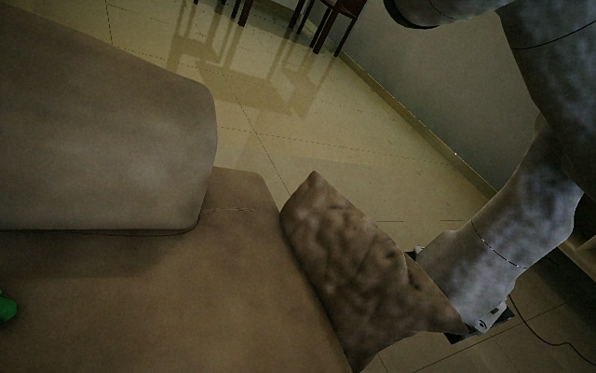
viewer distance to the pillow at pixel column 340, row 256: 56.3 cm
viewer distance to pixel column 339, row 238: 57.7 cm
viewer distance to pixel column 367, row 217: 60.0 cm
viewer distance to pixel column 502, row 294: 54.0 cm
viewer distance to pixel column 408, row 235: 160.4 cm
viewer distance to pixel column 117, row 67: 44.3 cm
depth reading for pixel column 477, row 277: 53.9 cm
